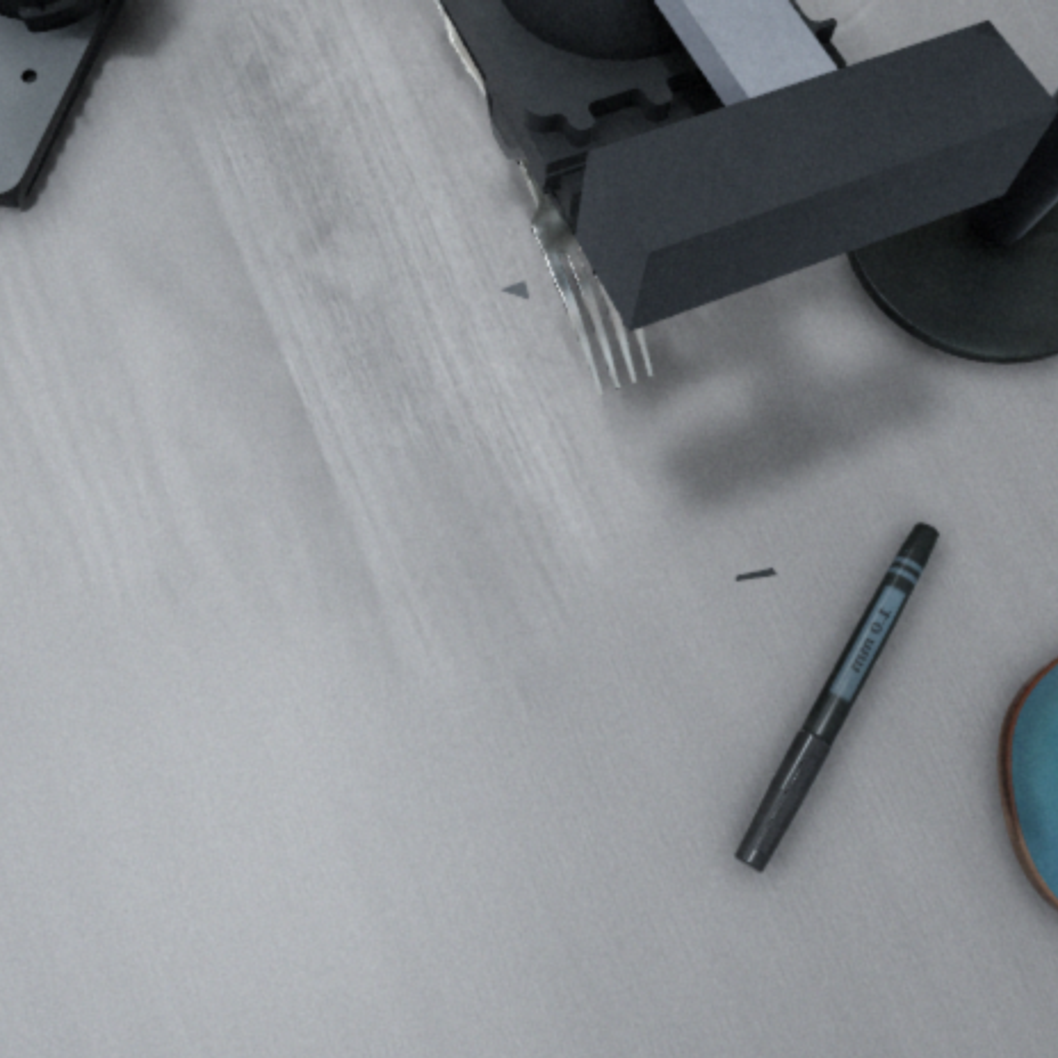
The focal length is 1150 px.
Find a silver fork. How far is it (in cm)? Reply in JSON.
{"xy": [550, 235], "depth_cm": 36.4}
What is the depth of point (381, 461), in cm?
41.9
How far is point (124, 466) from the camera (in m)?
0.416
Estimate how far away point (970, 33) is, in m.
0.229
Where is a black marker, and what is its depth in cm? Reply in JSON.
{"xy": [833, 698], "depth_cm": 39.2}
